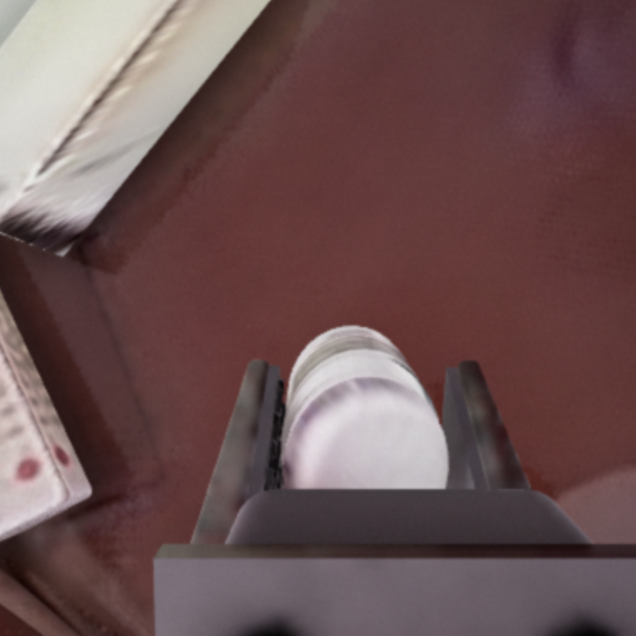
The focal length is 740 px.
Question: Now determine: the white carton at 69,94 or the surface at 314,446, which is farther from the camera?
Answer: The white carton at 69,94.

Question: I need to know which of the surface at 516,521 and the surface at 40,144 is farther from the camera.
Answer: The surface at 40,144.

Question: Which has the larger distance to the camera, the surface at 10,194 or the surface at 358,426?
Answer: The surface at 10,194.

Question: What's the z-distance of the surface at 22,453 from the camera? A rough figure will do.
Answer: About 0.22 m.

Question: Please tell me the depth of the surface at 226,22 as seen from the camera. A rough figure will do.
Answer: About 0.24 m.

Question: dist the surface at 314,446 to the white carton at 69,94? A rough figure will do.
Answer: About 0.15 m.

